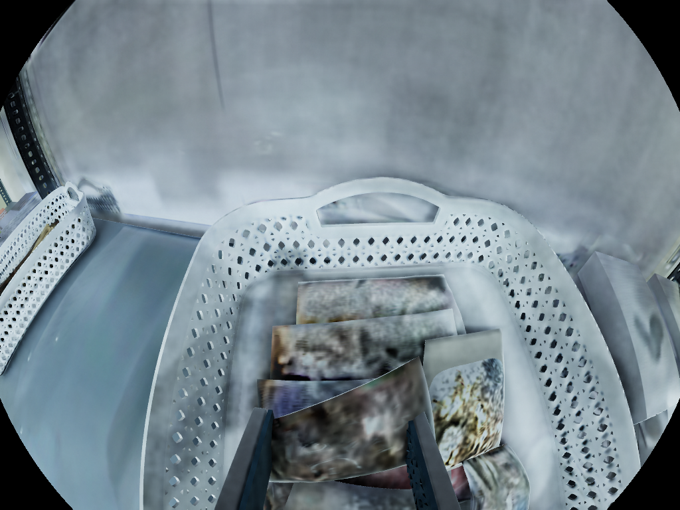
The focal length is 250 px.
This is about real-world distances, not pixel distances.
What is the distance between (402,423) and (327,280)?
0.136 m

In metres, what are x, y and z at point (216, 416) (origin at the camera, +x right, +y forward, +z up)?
(-0.078, 0.124, -0.102)

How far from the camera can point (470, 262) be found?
0.223 meters

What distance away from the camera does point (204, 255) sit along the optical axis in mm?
153

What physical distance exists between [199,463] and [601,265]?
0.299m

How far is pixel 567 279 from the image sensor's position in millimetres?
130

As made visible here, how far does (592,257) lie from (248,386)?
280mm

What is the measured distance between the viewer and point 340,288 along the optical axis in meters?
0.202

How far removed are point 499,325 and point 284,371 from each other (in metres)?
0.175

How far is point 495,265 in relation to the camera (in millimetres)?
208

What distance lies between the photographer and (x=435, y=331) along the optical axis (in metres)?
0.169

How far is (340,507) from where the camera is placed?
8.4cm

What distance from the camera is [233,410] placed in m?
0.138

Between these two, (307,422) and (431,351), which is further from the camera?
(431,351)

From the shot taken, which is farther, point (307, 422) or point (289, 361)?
point (289, 361)

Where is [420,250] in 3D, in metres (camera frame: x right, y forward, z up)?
(0.070, 0.214, 0.004)
